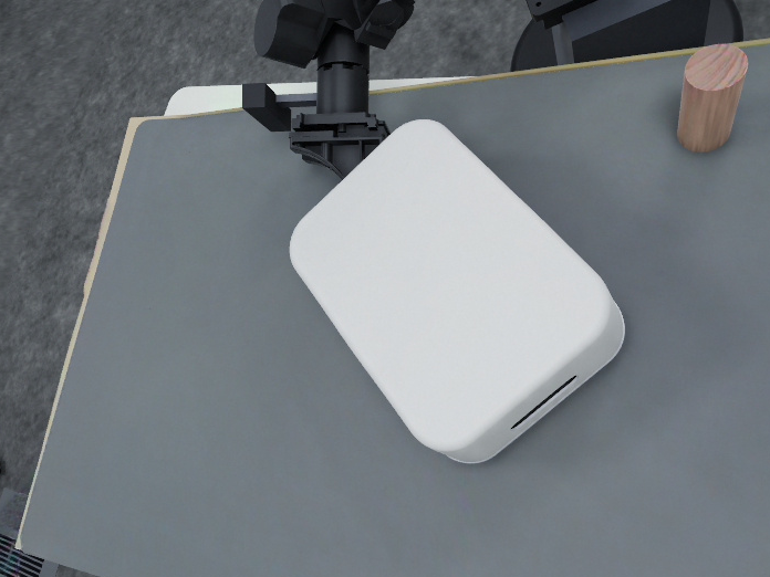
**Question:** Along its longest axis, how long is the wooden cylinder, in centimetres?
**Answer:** 9.9 cm

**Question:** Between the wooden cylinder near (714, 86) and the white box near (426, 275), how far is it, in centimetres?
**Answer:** 27.2 cm

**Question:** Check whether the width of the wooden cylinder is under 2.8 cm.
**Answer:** No

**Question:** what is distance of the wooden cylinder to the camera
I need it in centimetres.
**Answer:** 46.9 cm

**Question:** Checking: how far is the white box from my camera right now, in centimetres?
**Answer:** 50.8 cm

